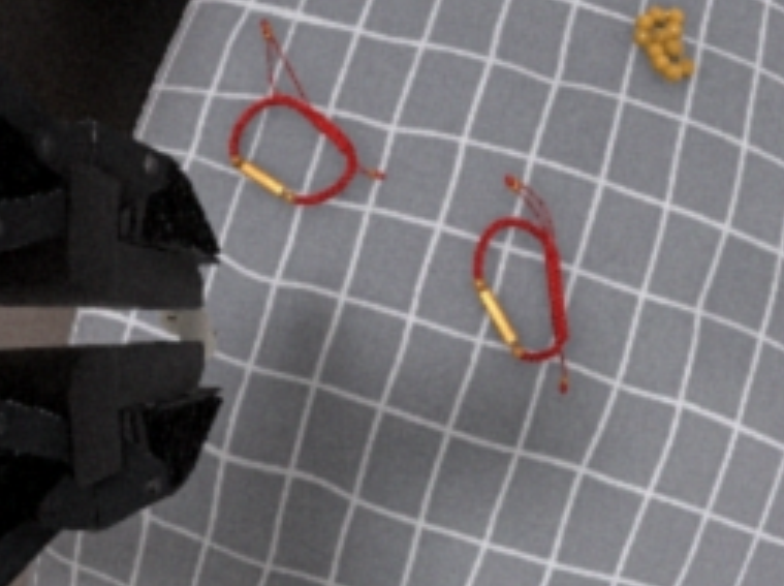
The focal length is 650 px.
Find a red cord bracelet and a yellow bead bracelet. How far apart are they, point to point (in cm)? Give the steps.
Red cord bracelet: pixel (289, 196), depth ≈ 33.7 cm
Yellow bead bracelet: pixel (661, 35), depth ≈ 31.9 cm
Gap across the image ≈ 22.8 cm
Depth gap = 33.7 - 31.9 = 1.8 cm
Distance = √(gap across the image² + depth gap²) = √(22.8² + 1.8²) = 22.9 cm
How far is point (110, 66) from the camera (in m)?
0.633
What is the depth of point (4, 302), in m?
0.117
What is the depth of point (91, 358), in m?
0.116
